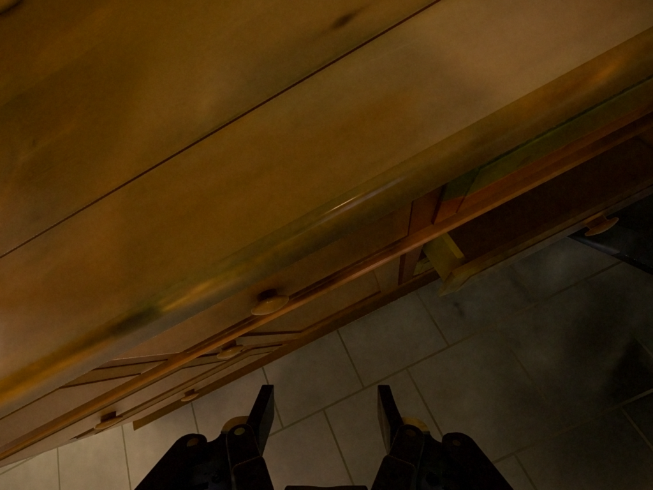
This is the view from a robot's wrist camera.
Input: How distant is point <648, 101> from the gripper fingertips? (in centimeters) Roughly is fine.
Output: 45 cm.
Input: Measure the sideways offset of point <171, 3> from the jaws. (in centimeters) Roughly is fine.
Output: Left by 12 cm.
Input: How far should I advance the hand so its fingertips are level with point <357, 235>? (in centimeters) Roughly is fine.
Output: 12 cm.
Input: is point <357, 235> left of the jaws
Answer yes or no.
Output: No.
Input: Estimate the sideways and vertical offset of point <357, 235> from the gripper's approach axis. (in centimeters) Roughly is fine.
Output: Right by 3 cm, then up by 10 cm.
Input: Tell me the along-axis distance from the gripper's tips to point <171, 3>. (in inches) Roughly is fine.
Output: 2 in.
